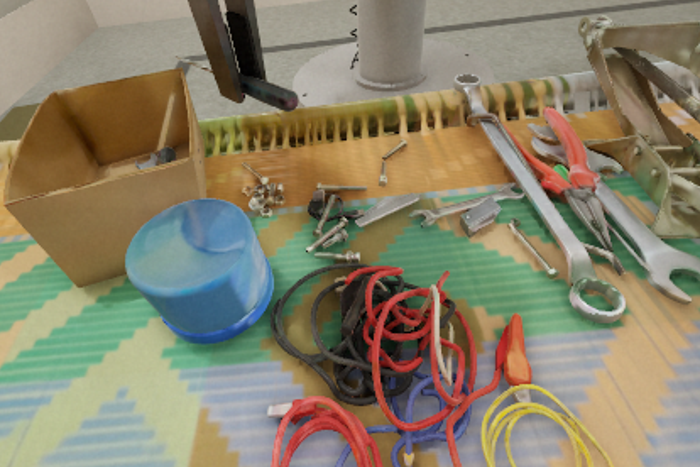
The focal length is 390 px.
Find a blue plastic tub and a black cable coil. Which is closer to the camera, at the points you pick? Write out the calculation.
Blue plastic tub: at (220, 249), depth ≈ 27.6 cm
Black cable coil: at (350, 362), depth ≈ 24.9 cm
Compare the depths: 24.9 < 27.6
Closer to the camera: black cable coil
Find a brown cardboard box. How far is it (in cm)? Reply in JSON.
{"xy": [68, 139], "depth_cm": 42.3}
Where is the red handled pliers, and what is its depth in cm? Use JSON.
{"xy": [577, 153], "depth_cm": 39.5}
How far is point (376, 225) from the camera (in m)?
0.383
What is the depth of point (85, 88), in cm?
42.4
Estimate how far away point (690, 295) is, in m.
0.297
